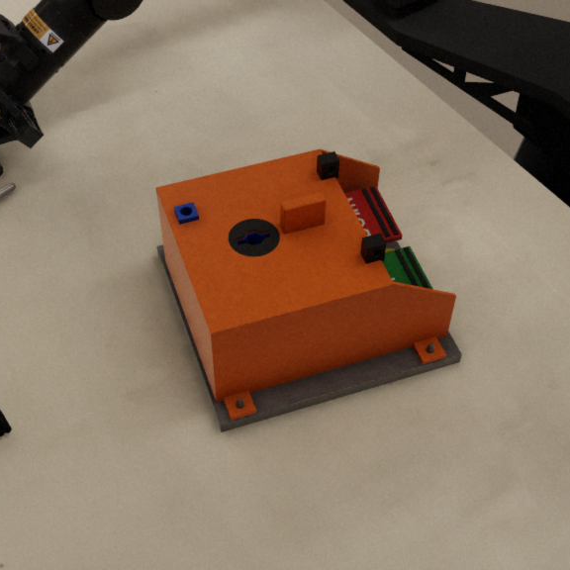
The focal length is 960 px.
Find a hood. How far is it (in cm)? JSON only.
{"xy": [320, 242], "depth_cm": 77.6}
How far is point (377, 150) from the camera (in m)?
1.00
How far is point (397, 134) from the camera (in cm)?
102.1
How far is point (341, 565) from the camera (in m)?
0.71
